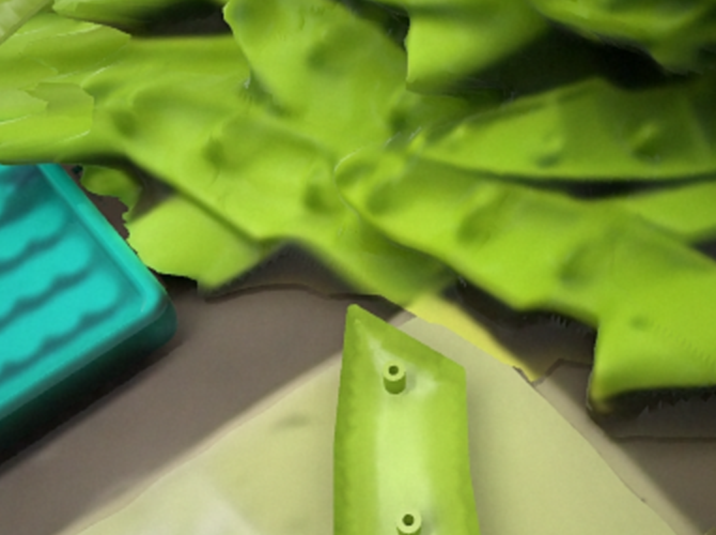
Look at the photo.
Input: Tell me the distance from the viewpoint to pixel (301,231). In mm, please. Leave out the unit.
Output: 208
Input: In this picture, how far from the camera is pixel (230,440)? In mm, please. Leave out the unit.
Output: 176
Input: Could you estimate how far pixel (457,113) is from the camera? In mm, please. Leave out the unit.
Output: 205
